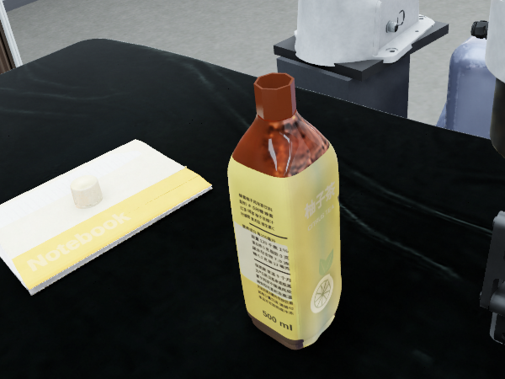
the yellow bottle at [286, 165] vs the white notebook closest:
the yellow bottle
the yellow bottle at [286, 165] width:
2.9 in
